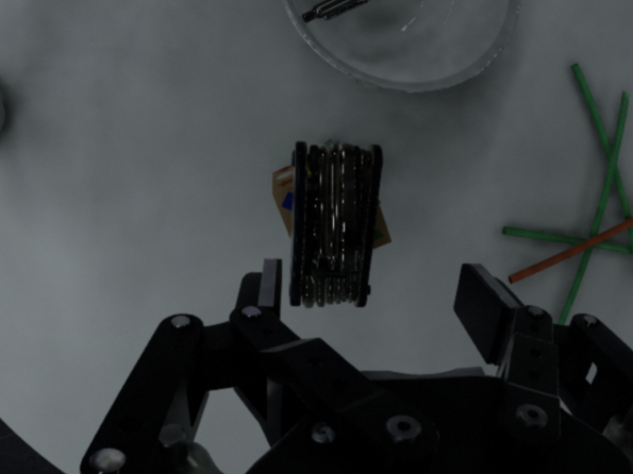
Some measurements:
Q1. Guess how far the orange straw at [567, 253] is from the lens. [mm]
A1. 322 mm

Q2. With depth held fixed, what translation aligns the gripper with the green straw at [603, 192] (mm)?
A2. right by 262 mm, then up by 2 mm

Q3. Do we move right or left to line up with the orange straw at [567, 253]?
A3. right

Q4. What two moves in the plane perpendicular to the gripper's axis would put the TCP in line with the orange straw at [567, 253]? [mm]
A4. right by 224 mm, then down by 54 mm

